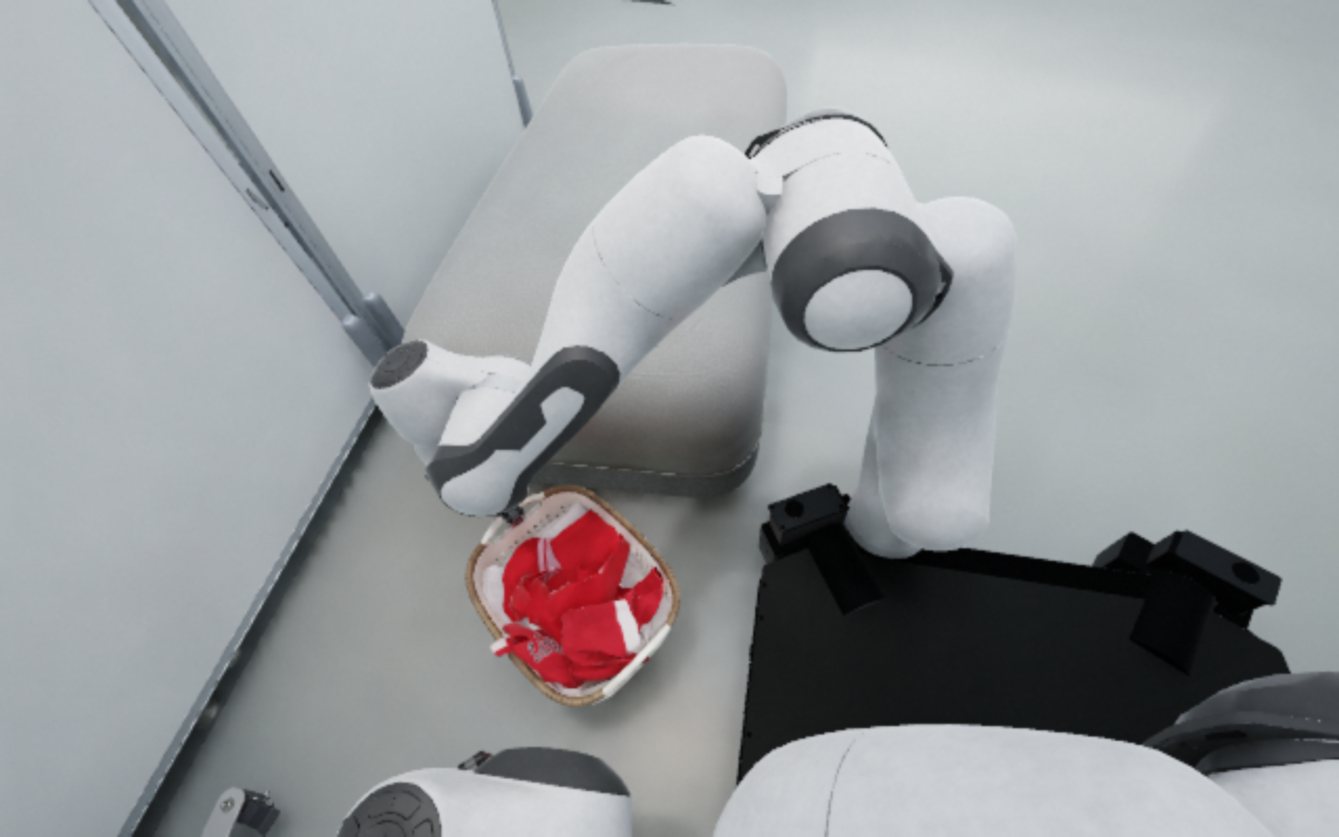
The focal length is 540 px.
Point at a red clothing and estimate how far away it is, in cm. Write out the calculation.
Position in the image: (576, 570)
Edges: (509, 619), (617, 531)
Size in the image = √((617 − 509)² + (619 − 531)²) = 139 px
Actual size ≈ 20.0 cm
Depth = focal length × actual size / size in the image = 540 × 20.0 / 139 = 77.7 cm
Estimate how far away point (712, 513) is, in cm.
97.2
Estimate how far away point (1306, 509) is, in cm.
88.4
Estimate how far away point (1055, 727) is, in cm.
63.0
